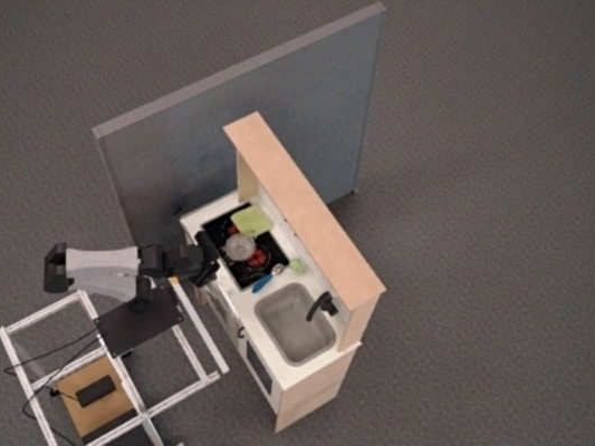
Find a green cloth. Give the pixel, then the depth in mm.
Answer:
(240, 219), 2272 mm

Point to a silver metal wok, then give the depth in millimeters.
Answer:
[238, 242], 2233 millimeters

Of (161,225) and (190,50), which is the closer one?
(161,225)

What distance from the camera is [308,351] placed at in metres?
2.157

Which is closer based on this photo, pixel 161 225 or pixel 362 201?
pixel 161 225

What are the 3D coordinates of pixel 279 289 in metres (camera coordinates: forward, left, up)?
(2.173, 0.055, -0.205)

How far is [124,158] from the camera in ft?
6.914

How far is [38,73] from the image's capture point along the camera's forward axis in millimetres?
3357

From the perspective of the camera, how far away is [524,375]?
110.43 inches

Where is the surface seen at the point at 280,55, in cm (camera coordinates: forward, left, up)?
(215.5, 5.1, 51.5)

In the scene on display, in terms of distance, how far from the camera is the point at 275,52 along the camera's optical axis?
2.158 metres

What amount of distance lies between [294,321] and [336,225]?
0.501 m

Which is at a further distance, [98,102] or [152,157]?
[98,102]

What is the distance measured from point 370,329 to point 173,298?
1005mm

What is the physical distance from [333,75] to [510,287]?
1.245 metres

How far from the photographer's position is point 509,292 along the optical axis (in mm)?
2969

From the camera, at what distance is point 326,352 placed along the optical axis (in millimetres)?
2091

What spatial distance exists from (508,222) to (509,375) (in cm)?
69.3

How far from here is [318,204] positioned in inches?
72.48
